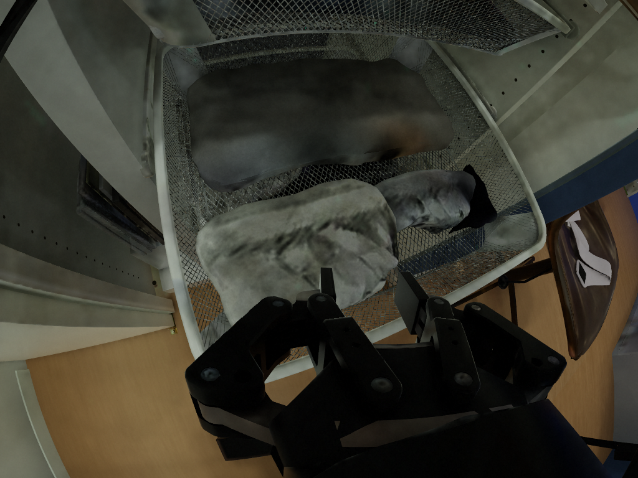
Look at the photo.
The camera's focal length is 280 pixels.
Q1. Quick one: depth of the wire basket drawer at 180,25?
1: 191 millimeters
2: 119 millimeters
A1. 2

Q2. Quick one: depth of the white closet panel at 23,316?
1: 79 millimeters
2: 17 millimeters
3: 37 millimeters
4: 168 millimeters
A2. 4

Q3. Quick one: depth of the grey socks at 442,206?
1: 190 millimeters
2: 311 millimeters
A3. 2

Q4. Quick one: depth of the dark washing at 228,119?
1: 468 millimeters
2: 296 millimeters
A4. 2

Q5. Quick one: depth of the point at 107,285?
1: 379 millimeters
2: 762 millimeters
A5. 1

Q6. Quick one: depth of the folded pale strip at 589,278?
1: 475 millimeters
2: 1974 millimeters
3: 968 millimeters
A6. 1

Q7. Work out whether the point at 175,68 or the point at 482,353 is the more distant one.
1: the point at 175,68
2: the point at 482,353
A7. 1

